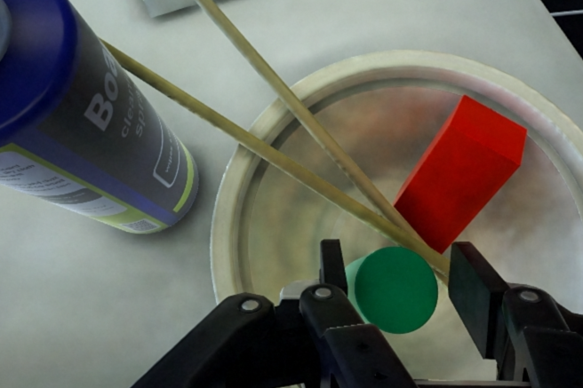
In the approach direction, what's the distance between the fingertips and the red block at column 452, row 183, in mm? Approx. 24 millimeters
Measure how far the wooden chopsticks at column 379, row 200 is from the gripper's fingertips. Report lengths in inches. Approx. 1.2 inches
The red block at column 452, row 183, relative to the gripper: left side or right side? Right
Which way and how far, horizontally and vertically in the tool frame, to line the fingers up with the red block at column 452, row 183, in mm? Right 27 millimeters, up 22 millimeters
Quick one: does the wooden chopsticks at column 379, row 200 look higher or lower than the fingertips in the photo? Higher
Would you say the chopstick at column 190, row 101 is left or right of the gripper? Left
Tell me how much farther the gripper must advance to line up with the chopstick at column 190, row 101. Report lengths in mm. Approx. 14 millimeters
